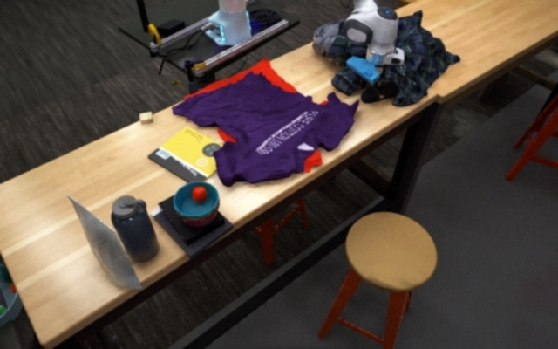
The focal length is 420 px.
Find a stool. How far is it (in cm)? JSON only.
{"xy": [266, 233], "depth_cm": 212.0}
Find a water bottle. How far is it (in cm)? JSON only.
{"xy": [135, 221], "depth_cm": 103.1}
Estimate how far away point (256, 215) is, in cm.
129.5
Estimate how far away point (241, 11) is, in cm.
173.6
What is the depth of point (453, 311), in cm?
211.0
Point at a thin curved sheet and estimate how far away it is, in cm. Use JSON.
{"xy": [112, 255], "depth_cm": 99.5}
